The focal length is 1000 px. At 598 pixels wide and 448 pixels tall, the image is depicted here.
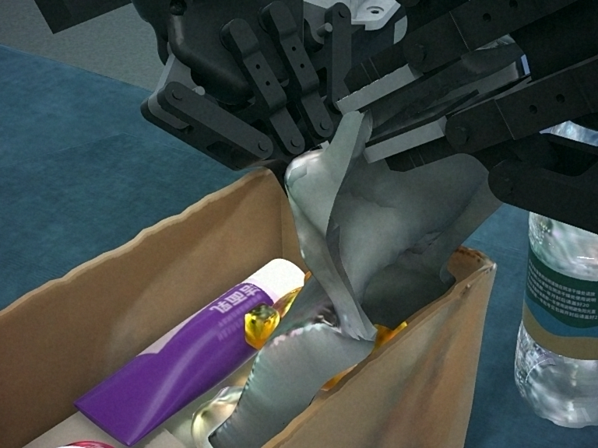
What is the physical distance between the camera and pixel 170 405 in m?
0.45

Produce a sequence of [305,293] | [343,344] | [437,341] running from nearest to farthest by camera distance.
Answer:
1. [343,344]
2. [305,293]
3. [437,341]

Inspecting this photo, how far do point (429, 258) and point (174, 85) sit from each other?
0.14 meters

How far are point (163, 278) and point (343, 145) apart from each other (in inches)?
7.24

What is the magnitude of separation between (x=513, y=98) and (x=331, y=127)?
232 millimetres

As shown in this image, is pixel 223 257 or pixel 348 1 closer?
pixel 223 257

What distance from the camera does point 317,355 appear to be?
1.159 ft

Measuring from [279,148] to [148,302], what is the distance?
0.314 ft

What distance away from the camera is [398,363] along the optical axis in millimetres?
399

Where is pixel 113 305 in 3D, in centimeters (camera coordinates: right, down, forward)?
(-8.5, 3.7, 45.5)

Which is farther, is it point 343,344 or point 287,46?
point 287,46

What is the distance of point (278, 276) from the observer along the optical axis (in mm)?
506

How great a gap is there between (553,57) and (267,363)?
0.545 ft

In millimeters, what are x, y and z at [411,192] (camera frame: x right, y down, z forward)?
(40, -11, 353)

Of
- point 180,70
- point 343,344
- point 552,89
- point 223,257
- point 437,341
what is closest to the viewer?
point 552,89

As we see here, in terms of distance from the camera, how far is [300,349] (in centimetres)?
35.6

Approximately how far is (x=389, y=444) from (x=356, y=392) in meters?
0.06

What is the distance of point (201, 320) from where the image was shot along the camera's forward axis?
0.48 metres

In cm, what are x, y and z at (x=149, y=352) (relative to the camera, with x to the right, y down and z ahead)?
(-7.0, 6.1, 47.1)

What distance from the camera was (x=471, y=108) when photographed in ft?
0.91

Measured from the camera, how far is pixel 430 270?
0.42 metres

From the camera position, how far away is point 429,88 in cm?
31.3

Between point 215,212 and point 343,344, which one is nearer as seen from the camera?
point 343,344
